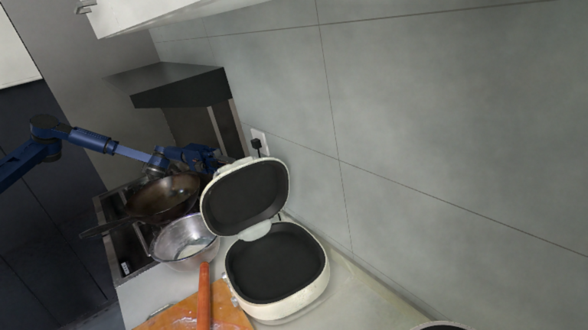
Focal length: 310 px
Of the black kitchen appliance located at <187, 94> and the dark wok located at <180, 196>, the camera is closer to the black kitchen appliance.
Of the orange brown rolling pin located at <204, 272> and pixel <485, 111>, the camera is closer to pixel <485, 111>.
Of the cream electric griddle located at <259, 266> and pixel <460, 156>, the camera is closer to pixel <460, 156>.
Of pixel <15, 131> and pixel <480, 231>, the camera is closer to pixel <480, 231>.
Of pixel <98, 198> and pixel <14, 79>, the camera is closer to pixel <14, 79>.
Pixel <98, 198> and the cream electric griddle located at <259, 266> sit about 1.22 m from each other.
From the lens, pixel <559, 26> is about 0.32 m away.
